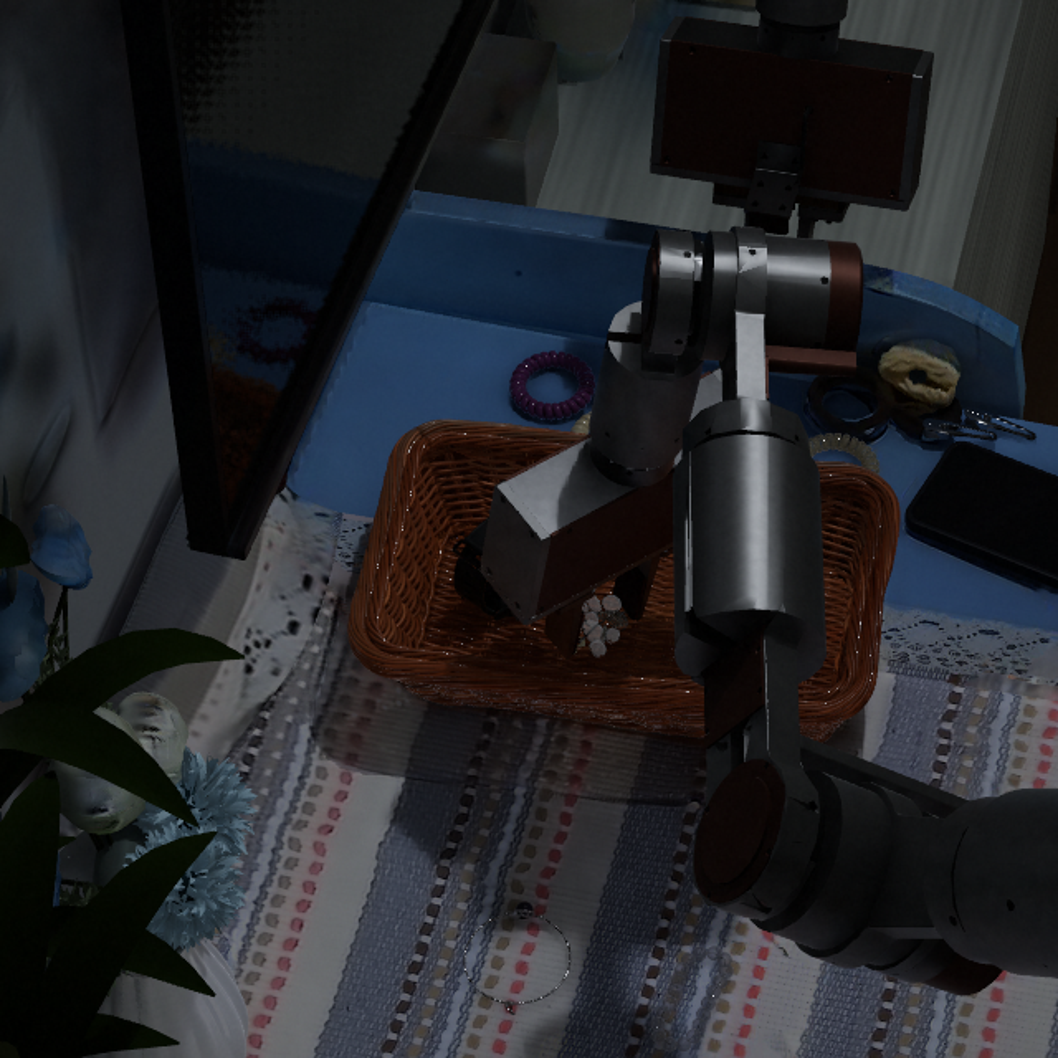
Determine whether the purple coil ring near [514, 389] is wider than 0.04 metres. (Y/N) Y
The cream hair tie near [921, 357]: how wide? (in m) Close to 0.05 metres.
